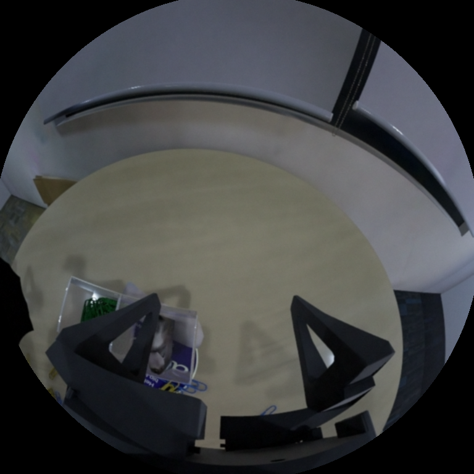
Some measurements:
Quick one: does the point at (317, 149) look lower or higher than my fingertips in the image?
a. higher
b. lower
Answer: a.
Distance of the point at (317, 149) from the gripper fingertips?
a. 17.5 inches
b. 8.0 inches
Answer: a.
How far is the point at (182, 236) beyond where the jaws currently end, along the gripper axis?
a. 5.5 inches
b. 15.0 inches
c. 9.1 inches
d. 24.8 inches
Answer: a.
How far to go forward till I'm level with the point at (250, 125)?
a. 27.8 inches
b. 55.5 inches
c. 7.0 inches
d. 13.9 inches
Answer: d.
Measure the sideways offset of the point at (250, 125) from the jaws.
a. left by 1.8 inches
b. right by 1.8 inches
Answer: b.
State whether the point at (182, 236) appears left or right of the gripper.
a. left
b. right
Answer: a.
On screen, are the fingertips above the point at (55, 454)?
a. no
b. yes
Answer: b.
